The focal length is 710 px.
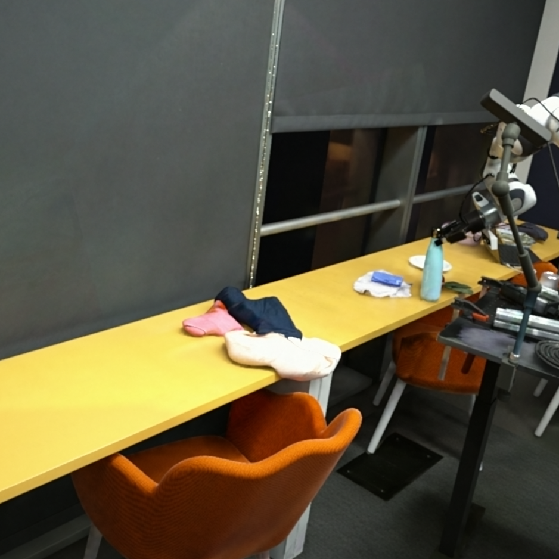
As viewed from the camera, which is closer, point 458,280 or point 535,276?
point 535,276

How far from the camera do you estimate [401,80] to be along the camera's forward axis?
278.6cm

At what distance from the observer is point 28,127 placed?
166.3 centimetres

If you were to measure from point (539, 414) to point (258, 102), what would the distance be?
2.113m

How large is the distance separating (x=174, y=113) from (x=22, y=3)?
1.722 feet

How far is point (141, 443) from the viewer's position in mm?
2316

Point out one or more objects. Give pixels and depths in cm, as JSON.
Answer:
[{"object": "navy cloth", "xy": [235, 304], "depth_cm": 209.9}, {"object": "white cloth", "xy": [360, 286], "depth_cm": 252.8}, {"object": "light blue bottle", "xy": [431, 275], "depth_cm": 244.4}, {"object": "chair", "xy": [156, 506], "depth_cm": 147.1}, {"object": "pink cloth", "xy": [221, 320], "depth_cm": 204.9}]

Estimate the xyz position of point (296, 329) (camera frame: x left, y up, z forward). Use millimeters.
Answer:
(-48, -143, 2009)

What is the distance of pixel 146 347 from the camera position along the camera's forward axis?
75.10 inches

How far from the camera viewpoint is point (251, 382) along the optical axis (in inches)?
70.51

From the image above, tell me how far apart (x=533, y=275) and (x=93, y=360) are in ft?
3.599

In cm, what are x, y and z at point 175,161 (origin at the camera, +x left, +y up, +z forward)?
(30.1, 34.2, 203.9)

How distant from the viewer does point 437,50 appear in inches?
114.70

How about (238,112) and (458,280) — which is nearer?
(238,112)

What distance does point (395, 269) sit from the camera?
279.4cm

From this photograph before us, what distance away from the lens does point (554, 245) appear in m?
3.429

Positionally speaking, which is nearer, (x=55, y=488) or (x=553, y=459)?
(x=55, y=488)

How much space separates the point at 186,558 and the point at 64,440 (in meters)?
0.381
